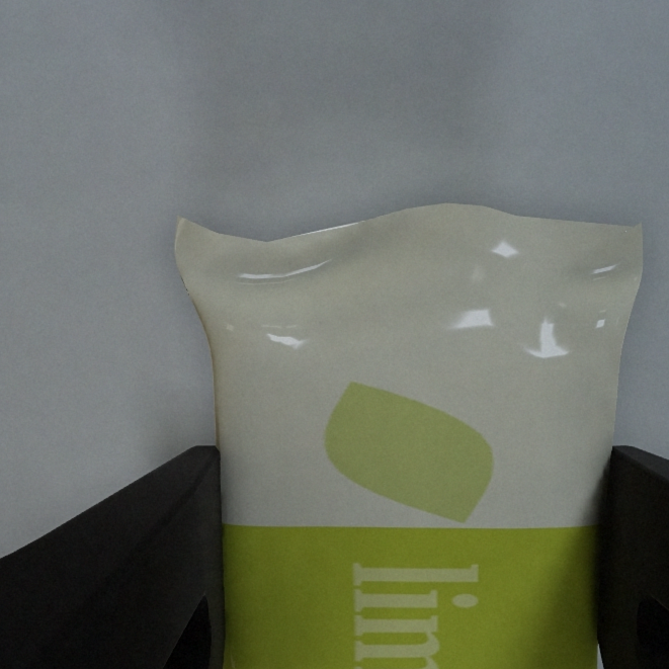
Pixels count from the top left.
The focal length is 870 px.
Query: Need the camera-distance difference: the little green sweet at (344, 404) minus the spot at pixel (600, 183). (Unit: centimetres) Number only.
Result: -4.1
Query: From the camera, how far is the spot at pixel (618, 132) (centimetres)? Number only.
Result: 11.6
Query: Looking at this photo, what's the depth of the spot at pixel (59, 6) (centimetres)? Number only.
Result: 11.3
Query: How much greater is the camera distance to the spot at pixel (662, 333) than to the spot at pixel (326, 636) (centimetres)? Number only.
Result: 4.1
